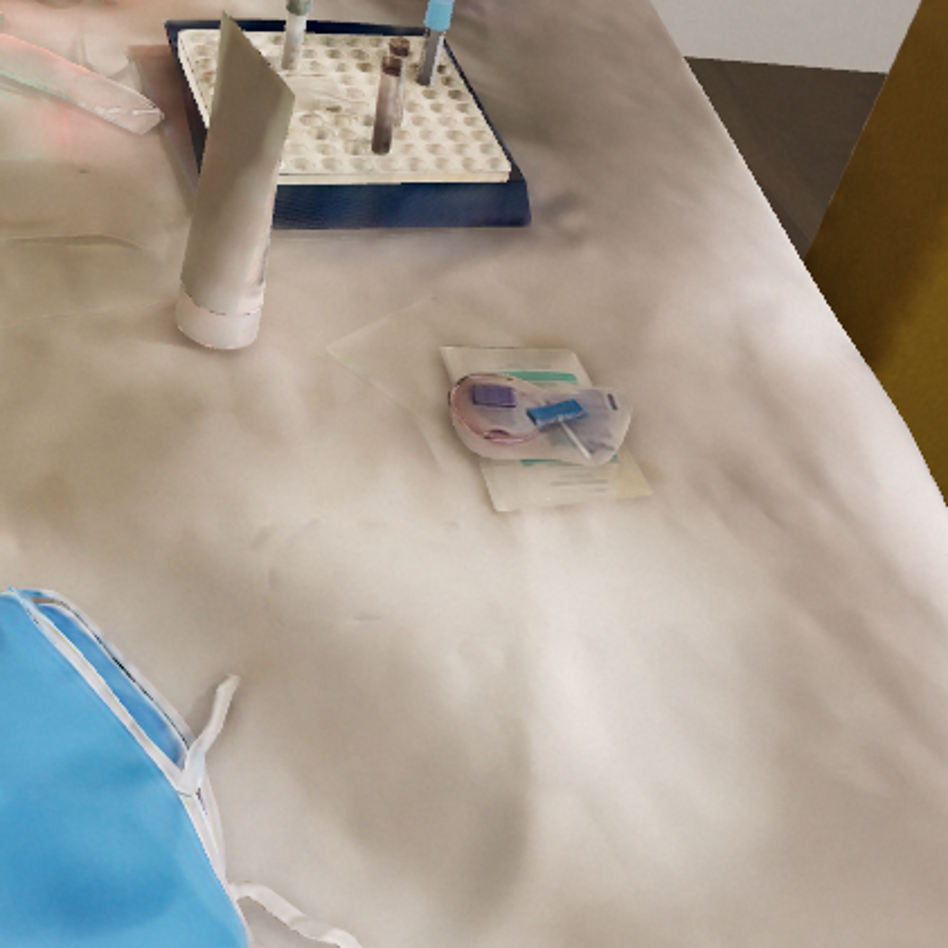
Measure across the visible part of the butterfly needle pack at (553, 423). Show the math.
Physical size ≈ 8.9 cm
Opposite edges: (448, 409), (625, 433)
Apparent size = √((625 − 448)² + (433 − 409)²) = 179 px
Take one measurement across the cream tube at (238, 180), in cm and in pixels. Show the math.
Physical size ≈ 12.0 cm
Opposite edges: (218, 312), (259, 52)
Apparent size = √((259 − 218)² + (312 − 52)²) = 263 px
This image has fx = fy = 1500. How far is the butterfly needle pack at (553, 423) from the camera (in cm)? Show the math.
Distance from the camera = focal length × physical size / apparent size = 1500 × 8.9 / 179 = 74.6 cm
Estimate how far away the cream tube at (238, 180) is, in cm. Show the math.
Distance from the camera = focal length × physical size / apparent size = 1500 × 12.0 / 263 = 68.4 cm
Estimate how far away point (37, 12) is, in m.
0.938
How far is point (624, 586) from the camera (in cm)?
67.2
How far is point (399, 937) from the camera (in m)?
0.533
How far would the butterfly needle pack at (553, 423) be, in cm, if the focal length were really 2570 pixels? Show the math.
Distance from the camera = focal length × physical size / apparent size = 2570 × 8.9 / 179 = 127.8 cm
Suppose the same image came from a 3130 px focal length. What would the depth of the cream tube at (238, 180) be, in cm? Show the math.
Distance from the camera = focal length × physical size / apparent size = 3130 × 12.0 / 263 = 142.8 cm
